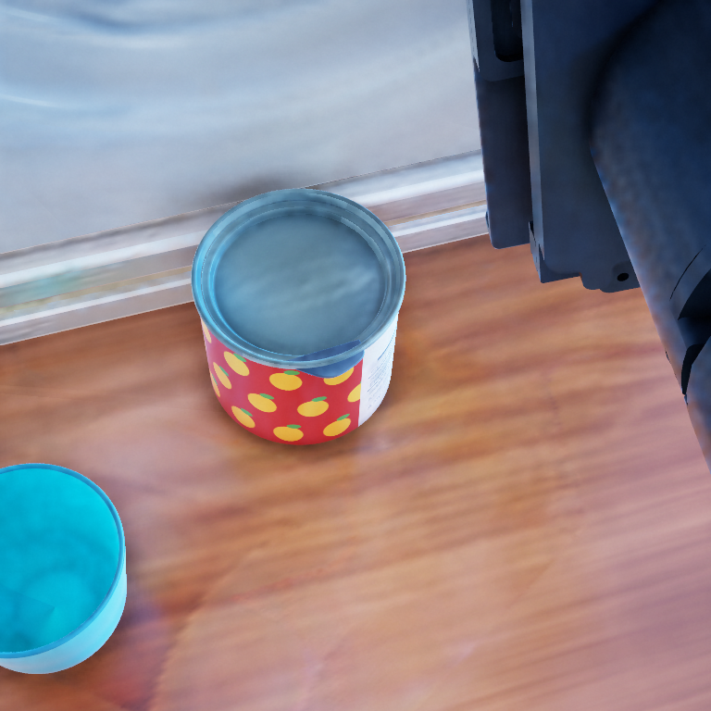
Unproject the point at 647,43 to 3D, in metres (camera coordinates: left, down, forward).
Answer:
(-0.045, -0.048, 0.171)

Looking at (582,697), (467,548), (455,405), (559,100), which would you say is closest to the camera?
(559,100)

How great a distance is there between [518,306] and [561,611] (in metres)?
0.112

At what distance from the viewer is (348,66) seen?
340mm

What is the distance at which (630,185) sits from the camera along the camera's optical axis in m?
0.170

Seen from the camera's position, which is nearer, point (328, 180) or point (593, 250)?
point (593, 250)

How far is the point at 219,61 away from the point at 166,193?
0.147 ft

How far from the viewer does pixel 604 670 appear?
337 millimetres

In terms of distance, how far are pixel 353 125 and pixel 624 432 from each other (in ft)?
0.451

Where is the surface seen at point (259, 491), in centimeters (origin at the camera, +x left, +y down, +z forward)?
(3.1, 4.4, 36.3)

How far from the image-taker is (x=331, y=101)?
1.122 ft

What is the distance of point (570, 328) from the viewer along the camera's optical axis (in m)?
0.398

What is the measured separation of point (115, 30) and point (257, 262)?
8.0cm

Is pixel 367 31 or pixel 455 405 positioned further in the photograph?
pixel 455 405

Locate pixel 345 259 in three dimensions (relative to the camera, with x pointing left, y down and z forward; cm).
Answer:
(0.3, -3.0, 34.9)

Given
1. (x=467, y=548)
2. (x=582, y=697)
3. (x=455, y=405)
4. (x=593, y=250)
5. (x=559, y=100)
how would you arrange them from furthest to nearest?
(x=455, y=405)
(x=467, y=548)
(x=582, y=697)
(x=593, y=250)
(x=559, y=100)

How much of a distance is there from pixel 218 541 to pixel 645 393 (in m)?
0.154

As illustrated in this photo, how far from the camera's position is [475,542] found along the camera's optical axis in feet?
1.170

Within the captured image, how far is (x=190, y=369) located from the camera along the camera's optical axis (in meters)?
0.385

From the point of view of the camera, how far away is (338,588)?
348mm

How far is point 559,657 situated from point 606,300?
13.3 centimetres

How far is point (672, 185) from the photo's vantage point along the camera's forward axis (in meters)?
0.158

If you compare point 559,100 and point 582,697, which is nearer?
point 559,100
